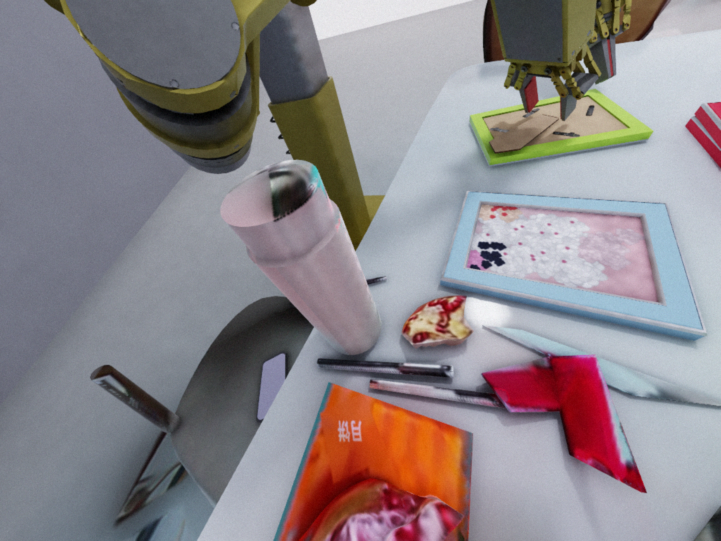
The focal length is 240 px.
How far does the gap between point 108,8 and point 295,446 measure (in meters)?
0.321

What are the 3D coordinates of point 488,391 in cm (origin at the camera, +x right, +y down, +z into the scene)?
(12.0, 11.3, 22.7)

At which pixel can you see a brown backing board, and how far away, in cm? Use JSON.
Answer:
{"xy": [541, 119], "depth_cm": 43.2}

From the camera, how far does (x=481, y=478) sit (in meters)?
0.194

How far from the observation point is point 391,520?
146mm

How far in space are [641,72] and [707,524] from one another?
28.25 inches

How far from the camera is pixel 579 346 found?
0.231 m

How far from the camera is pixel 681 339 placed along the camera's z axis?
0.216 m

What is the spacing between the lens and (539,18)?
279 mm

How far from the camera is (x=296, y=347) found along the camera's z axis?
0.602 m

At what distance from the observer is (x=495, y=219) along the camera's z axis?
0.331m

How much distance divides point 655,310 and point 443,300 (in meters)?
0.182

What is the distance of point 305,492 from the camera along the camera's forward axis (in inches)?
7.23

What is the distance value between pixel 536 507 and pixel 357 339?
0.593 ft

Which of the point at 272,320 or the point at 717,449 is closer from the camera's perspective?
the point at 717,449

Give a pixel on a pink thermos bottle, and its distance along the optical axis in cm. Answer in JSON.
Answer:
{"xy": [315, 274], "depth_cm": 15.4}

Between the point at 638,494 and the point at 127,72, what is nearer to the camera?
the point at 127,72

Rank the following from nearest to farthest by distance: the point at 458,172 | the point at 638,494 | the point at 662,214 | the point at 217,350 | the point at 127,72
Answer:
the point at 127,72
the point at 638,494
the point at 662,214
the point at 458,172
the point at 217,350

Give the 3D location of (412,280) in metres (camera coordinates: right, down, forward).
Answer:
(0.067, 0.013, 0.317)
